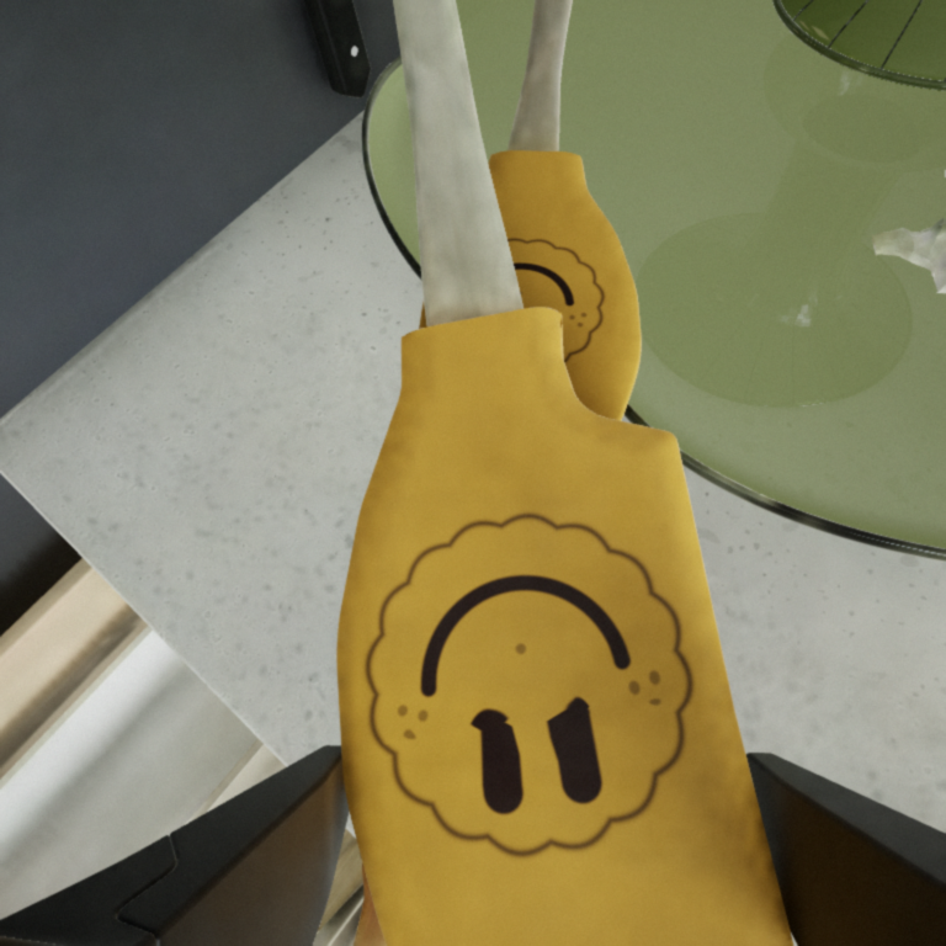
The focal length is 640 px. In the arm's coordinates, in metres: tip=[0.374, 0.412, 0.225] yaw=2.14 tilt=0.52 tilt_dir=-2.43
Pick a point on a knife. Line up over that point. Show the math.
Knife: at (346, 76)
Going straight down, the gripper lands at: (540, 778)
Offset right in the image ≈ -0.091 m
Offset up in the image ≈ 0.324 m
Image right, in the arm's axes = (cos(yaw), sin(yaw)) = (cos(2.14), sin(2.14)) = (-0.539, 0.842)
Image up, in the arm's axes = (-sin(yaw), cos(yaw)) = (-0.842, -0.539)
Move = offset right * image right + offset up * image up = -0.091 * (-0.539, 0.842) + 0.324 * (-0.842, -0.539) = (-0.224, -0.251) m
New position = tip + move = (0.374, 0.412) + (-0.224, -0.251) = (0.150, 0.161) m
Length of the move = sqrt((-0.224)^2 + (-0.251)^2) = 0.336 m
Lined up already (within 0.02 m)? 0.336 >= 0.02, so no
